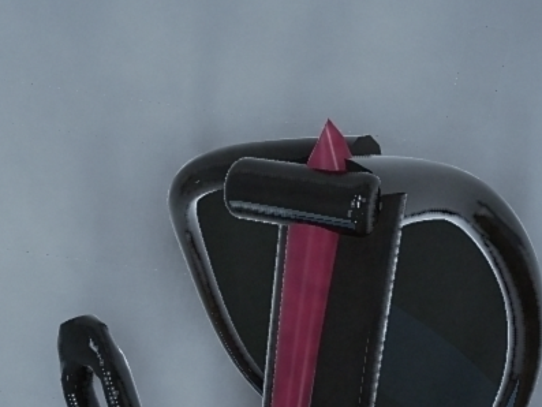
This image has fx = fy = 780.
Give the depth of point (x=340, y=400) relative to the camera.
It's roughly 2.2 inches from the lens.
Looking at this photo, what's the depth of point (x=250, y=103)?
Its depth is about 4.0 inches.
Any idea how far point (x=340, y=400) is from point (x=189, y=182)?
Around 1.3 inches, point to point.
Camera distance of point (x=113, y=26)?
The camera is 3.9 inches from point (x=113, y=26).
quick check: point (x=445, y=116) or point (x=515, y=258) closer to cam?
Should be point (x=515, y=258).
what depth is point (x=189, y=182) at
3.2 inches or so.
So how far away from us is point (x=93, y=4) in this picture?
The camera is 3.8 inches from point (x=93, y=4).
